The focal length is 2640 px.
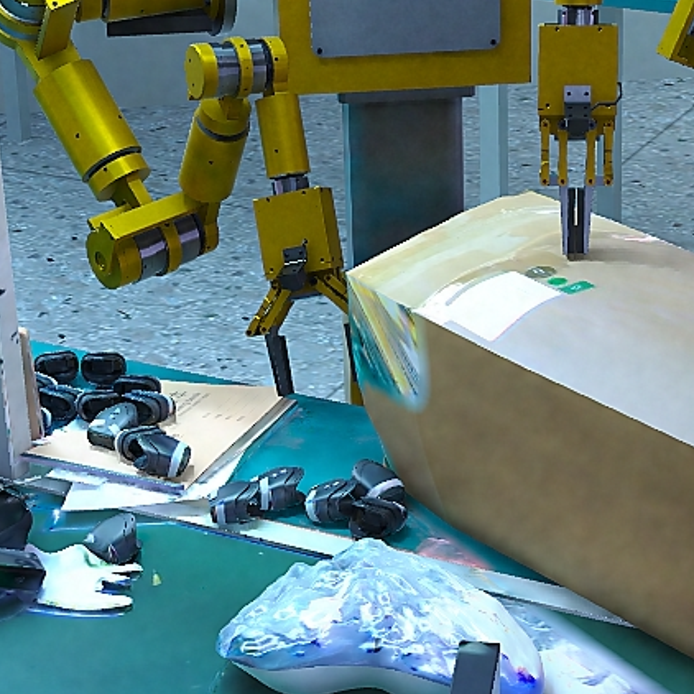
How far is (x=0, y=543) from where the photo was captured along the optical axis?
280.1 centimetres

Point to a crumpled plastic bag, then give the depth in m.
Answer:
[319, 652], 2.520 m

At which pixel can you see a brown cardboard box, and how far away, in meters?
(625, 362), 2.561 meters

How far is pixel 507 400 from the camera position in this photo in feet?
8.656

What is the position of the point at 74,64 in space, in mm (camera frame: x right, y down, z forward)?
(-325, -337, 3148)

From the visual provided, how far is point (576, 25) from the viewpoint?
2.714m

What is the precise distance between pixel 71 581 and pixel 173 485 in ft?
0.648

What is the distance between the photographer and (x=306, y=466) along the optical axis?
3.008 meters

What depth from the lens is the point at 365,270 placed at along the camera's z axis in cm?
284.1

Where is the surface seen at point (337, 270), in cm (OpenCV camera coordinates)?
(-1.0, -8.6, 297.1)

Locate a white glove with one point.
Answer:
(68, 578)

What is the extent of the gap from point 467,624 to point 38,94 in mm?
968

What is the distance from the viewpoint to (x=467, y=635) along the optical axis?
253.2 cm

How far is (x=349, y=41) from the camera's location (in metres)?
3.184

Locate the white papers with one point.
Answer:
(89,499)

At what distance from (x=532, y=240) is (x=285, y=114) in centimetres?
34.0

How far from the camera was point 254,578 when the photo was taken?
9.118ft

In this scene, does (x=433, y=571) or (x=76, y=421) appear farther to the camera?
(x=76, y=421)

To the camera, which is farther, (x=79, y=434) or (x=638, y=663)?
(x=79, y=434)

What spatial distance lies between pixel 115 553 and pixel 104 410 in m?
0.289

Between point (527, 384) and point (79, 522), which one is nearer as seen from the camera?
point (527, 384)
